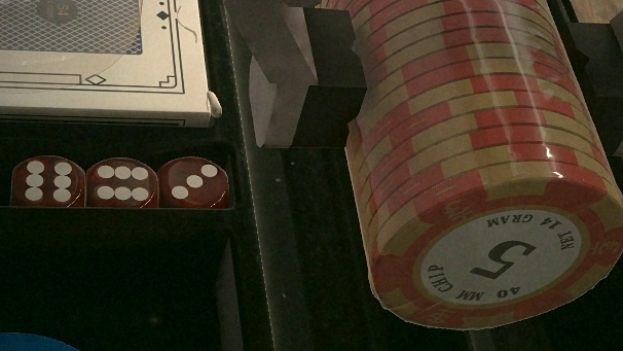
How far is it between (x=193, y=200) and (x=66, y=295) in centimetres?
3.5

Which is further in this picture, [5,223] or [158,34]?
[158,34]

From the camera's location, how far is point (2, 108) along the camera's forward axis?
257mm

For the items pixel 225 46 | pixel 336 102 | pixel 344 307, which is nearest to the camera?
pixel 336 102

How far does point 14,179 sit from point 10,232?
15mm

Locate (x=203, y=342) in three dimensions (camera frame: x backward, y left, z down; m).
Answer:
(-0.255, 0.024, 0.037)

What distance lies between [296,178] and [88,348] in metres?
0.07

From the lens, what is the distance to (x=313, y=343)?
0.26m

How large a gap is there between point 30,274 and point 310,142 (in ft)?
0.31

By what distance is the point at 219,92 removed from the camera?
27.9 cm

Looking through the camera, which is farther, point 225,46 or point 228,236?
point 225,46

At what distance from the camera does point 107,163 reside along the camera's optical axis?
0.26 metres

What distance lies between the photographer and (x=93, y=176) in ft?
0.85

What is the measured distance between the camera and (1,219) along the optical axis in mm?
242

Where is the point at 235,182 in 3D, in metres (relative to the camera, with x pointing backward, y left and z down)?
(-0.262, 0.017, 0.002)

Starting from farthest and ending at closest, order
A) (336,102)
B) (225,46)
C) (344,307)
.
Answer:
(225,46), (344,307), (336,102)

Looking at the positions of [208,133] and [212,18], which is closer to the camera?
[208,133]

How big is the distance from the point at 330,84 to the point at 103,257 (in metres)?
0.10

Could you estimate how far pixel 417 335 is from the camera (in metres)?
0.26

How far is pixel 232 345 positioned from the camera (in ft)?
0.80

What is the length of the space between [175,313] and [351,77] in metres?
0.10

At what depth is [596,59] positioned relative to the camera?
195 millimetres

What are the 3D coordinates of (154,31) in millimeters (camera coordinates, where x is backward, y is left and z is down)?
(-282, 38, -35)
